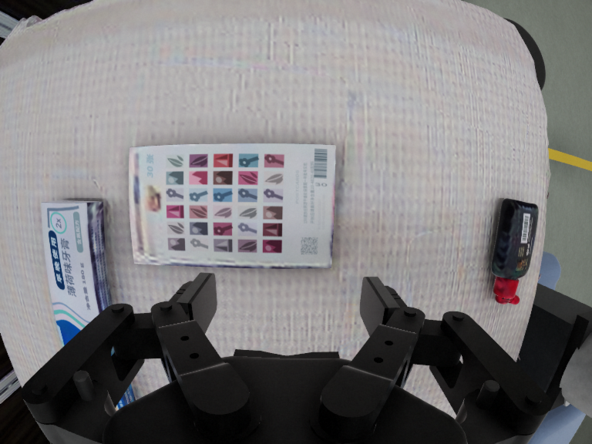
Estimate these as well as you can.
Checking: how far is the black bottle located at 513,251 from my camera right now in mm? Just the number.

228

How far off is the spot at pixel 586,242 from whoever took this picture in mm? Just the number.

1064

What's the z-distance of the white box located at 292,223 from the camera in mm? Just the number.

226

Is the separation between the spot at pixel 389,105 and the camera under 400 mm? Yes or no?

Yes

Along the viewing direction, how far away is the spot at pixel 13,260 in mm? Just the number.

231

